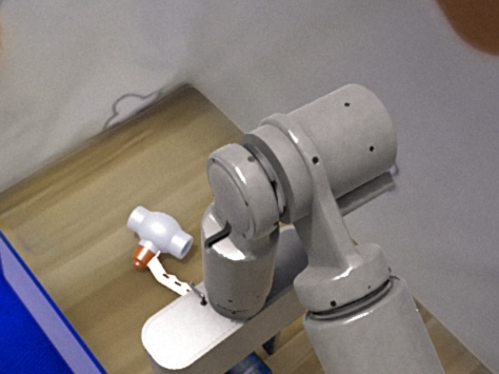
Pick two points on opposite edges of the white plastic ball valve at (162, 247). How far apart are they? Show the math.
Actual span: about 5.7 cm
Endpoints: (150, 267), (177, 224)
Apparent span = sqrt((177 - 150)^2 + (267 - 224)^2) = 51 px
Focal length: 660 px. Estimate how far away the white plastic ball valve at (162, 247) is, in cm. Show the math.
Depth = focal length * actual span / apparent span = 660 * 5.7 / 51 = 73.8 cm
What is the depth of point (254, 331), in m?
0.538
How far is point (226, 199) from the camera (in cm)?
38.6
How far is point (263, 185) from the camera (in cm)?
36.9
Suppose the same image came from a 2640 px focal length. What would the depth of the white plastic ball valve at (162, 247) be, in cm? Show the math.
Depth = focal length * actual span / apparent span = 2640 * 5.7 / 51 = 295.1 cm
